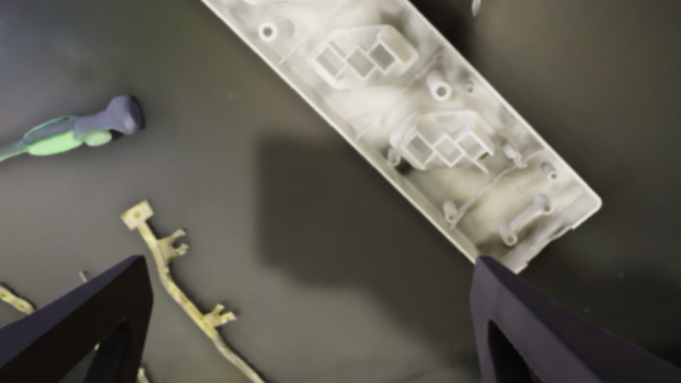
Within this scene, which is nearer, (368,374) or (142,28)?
(142,28)

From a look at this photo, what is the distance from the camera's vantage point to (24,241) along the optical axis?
1.005ft

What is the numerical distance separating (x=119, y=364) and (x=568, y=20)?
0.719ft

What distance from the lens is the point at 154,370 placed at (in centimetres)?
32.4

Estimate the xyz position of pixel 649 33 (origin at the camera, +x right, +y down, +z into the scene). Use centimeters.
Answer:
(13.2, -6.7, 23.8)

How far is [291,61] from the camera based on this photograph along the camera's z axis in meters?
0.256

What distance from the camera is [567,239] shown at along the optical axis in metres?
0.271

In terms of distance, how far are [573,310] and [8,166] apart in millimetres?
301

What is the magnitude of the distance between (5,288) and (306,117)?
203 millimetres

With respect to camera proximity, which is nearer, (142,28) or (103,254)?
(142,28)

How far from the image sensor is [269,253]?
29.2 cm

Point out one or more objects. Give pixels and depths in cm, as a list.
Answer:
- small screwdriver (93, 124): 26.5 cm
- yellowish contact strip (137, 213): 28.8 cm

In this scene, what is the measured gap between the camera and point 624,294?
27.7cm

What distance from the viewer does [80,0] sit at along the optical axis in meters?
0.260

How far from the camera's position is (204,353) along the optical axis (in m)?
0.316

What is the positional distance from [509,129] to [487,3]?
0.057m

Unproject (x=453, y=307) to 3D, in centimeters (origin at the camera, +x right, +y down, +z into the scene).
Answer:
(5.8, 5.9, 29.0)

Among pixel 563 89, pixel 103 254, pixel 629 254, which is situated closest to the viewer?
pixel 563 89
